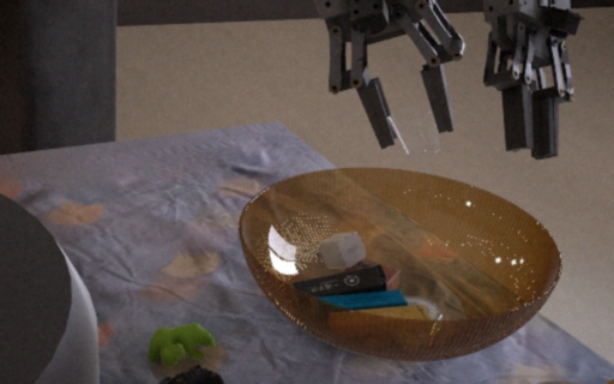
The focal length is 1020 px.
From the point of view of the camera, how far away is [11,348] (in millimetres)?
114

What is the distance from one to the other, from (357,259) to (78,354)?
0.789 m

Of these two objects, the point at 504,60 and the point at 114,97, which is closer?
the point at 504,60

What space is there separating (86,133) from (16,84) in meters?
0.119

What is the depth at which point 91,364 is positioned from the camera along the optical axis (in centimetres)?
12.2

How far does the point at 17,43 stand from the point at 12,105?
0.286 feet

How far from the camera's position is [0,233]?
0.451 ft

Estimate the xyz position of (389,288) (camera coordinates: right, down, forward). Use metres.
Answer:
(0.072, 0.085, 0.894)

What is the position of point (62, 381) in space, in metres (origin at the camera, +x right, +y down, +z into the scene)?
(-0.027, 0.021, 0.114)

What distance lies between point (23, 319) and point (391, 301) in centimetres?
73.6

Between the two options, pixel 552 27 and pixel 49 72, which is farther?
pixel 49 72

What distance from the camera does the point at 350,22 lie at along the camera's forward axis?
83.4 centimetres

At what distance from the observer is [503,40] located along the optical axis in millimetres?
961

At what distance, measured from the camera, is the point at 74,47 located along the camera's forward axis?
4.195 ft

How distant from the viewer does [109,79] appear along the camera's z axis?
4.375ft

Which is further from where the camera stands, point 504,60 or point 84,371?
point 504,60

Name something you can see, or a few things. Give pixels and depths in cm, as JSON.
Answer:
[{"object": "white plug charger", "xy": [331, 247], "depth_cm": 90.0}, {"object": "amber bowl", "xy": [486, 265], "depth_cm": 92.4}, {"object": "lime green animal toy", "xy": [188, 336], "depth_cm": 78.5}, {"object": "small clear plastic cup", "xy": [417, 133], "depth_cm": 85.4}, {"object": "black rectangular box", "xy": [362, 283], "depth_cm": 86.1}]

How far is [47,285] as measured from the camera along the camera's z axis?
127 millimetres
